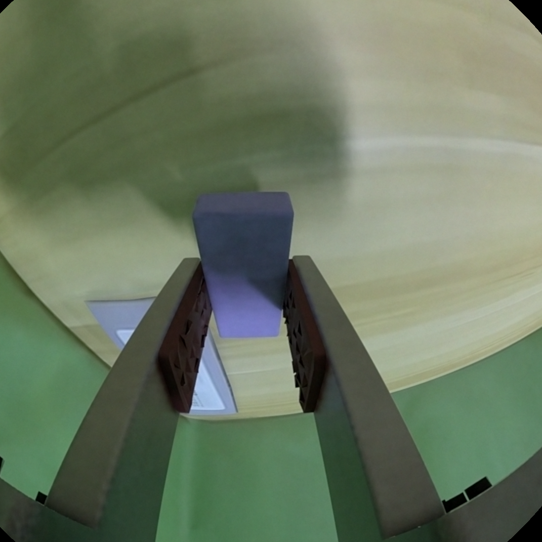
Compute the depth of the purple eraser at column 240, row 306 in camera coordinates. Answer in metres. No need to be exact. Answer: 0.07
What is the depth value of the spot at pixel column 39, row 269 in metres? No need to be exact. Answer: 0.12
Please identify which of the spot at pixel column 81, row 306 and the spot at pixel column 492, row 159 is nearest the camera. Answer: spot at pixel column 492, row 159
What is the distance between the camera and the spot at pixel column 534, row 237 in metres? No need to be exact. Answer: 0.13
I need the actual distance from the spot at pixel column 284, row 116 to the purple eraser at column 240, row 306, not the on-screen one. Answer in metres. No need to be exact. Answer: 0.07
In this photo, does the spot at pixel column 214, row 418 lie less than 0.19 m from the point the shot was taken from? Answer: No
